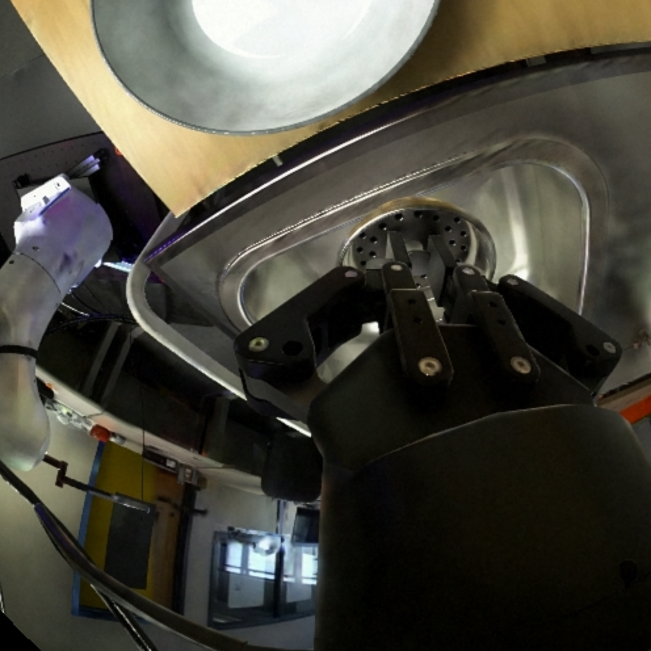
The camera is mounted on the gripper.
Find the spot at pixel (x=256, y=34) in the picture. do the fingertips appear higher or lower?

lower

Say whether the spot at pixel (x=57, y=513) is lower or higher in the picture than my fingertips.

lower

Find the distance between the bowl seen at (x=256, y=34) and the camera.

0.149 m

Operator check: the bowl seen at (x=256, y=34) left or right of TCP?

left

